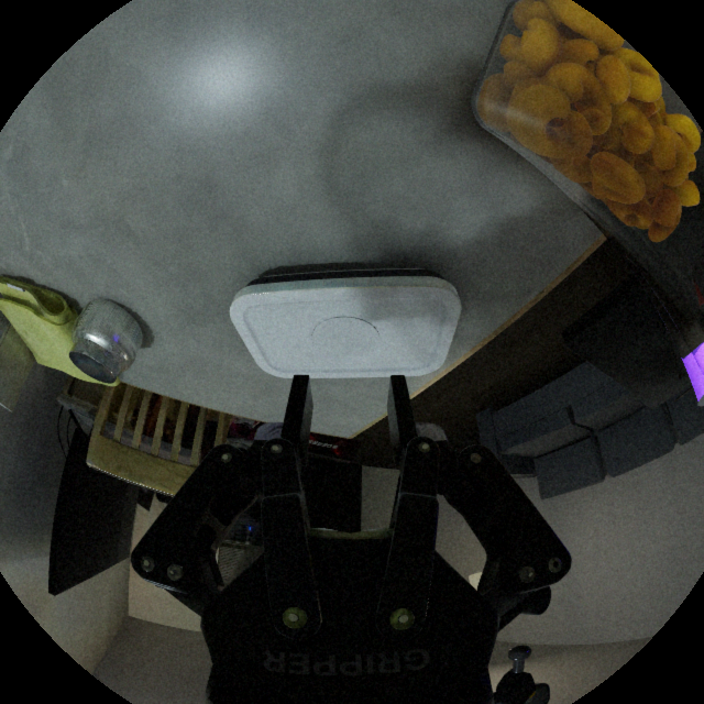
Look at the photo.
I'd like to know how much farther the wooden chair near <103, 448> is than the white lid near <384, 311> from where the camera is. (in cm) -> 37.4 centimeters
Is the silver round jar near <114, 340> less than 9.1 centimeters from the camera? -> no
Camera-to-silver cylinder near <88, 355> range? (in cm) -> 18.6 centimeters
Find the depth of the surface at <328, 307>. (in cm) -> 18.3 centimeters
How far does the surface at <448, 284> lie from the point of view of this shot? (in cm) -> 16.9 centimeters
Estimate, in the real 3D scene, the distance from the wooden chair near <103, 448> to the surface at <132, 453>. (in cm) -> 9.4 centimeters
How far away does the surface at <262, 404> sit from the point where this was shot? (in cm) -> 38.4 centimeters
Tell me the distance between the camera and the surface at <410, 311>. (in cm) -> 18.4 centimeters
